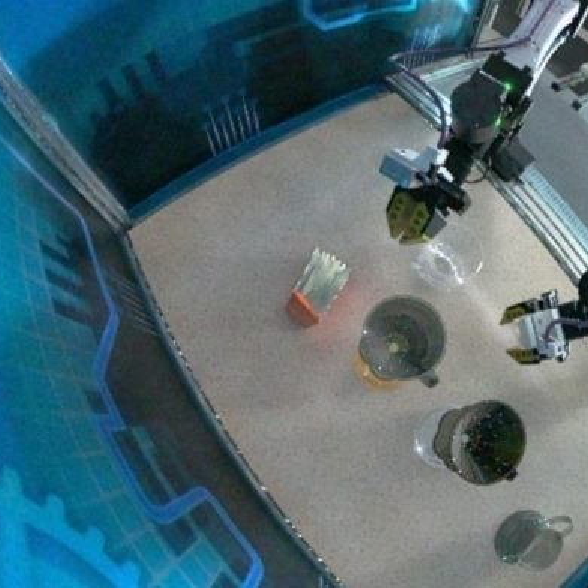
### Give an estimate of the distance between the dark grey dripper @ [419, 342] and the clear grey coffee server @ [543, 543]. (Unit: cm)
46.2 cm

### Which object has the greater depth, the dark grey dripper @ [419, 342] or the clear dripper @ [464, 254]?
the clear dripper

### How far from the camera would you say the orange coffee filter stand @ [311, 315] is in cm?
47.2 cm

### Compute the depth of the clear grey coffee server @ [543, 543] in camera coordinates. (Unit: cm)
39.9 cm

### Could you estimate how far the point at [273, 395] is from the camera in cm?
55.9 cm

### Order the point at [411, 12] and the black dripper @ [477, 464] by distance to the camera: which is closest?
the black dripper @ [477, 464]

### How far do you reckon the clear dripper @ [464, 254] is from the orange coffee filter stand @ [311, 315] in cm?
29.3 cm

